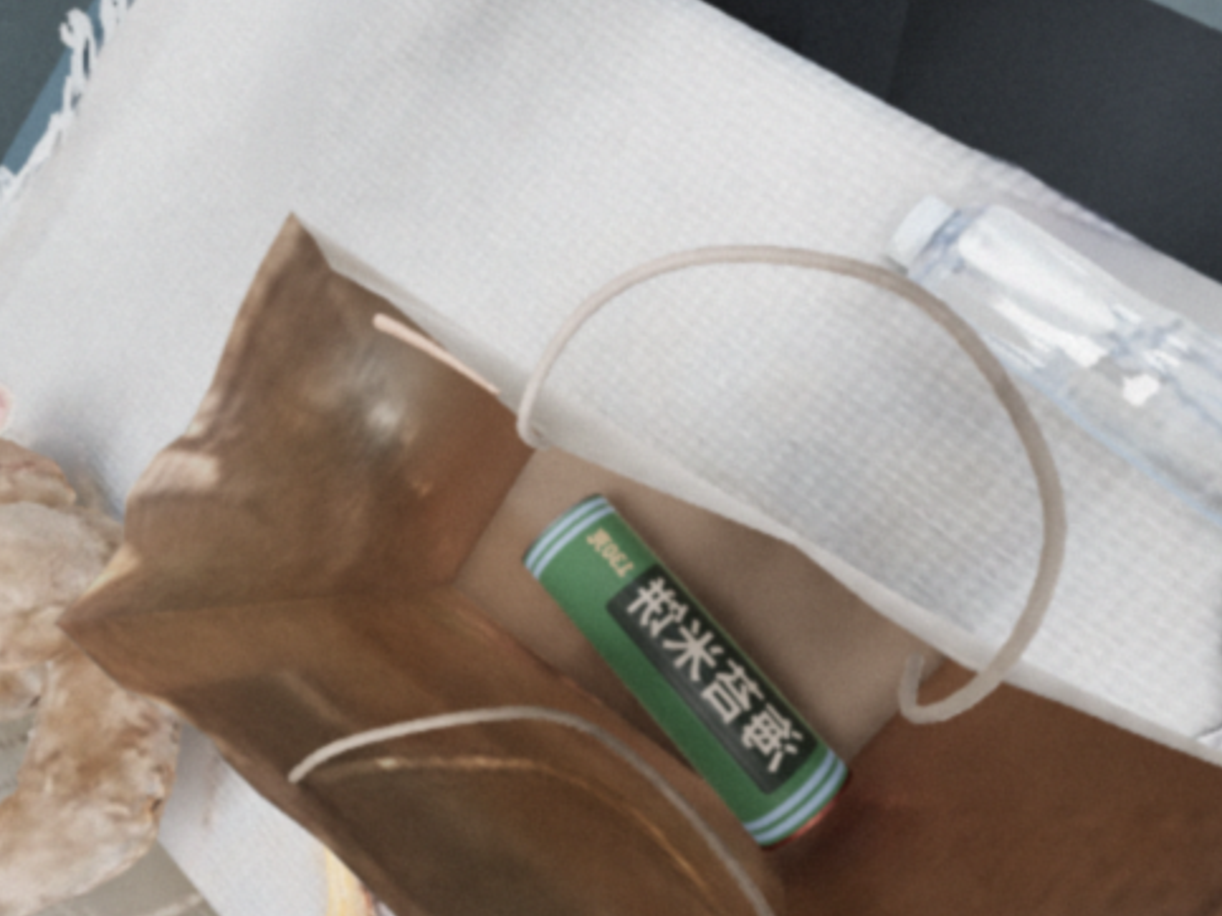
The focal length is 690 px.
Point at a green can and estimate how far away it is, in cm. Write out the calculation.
Location: (732, 707)
Opposite edges: (549, 525), (816, 820)
Size in the image = sqrt((816 - 549)^2 + (820 - 525)^2) = 398 px
Actual size ≈ 20.5 cm
Depth = focal length * actual size / size in the image = 690 * 20.5 / 398 = 35.5 cm
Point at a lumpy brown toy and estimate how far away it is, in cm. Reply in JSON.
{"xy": [41, 841], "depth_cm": 38.2}
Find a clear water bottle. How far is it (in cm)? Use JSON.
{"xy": [993, 264], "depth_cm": 34.4}
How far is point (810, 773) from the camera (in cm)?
35.1
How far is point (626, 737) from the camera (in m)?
0.410
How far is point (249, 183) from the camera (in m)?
0.546
